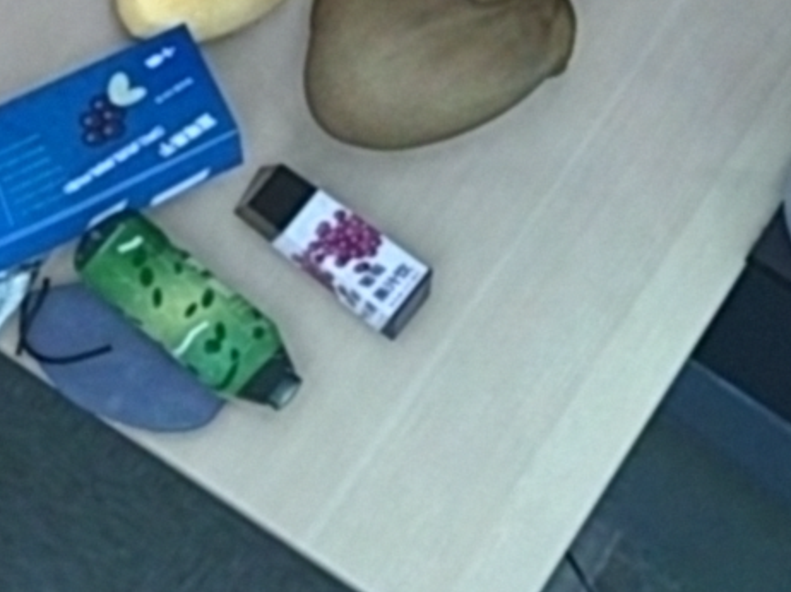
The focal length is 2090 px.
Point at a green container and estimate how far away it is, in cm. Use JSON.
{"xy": [223, 355], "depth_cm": 145.4}
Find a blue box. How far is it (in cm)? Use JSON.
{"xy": [50, 148], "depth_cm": 147.5}
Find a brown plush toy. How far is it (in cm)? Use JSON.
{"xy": [457, 2], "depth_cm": 144.3}
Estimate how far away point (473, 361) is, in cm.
152.2
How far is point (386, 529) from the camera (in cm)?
147.6
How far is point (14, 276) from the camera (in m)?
1.494
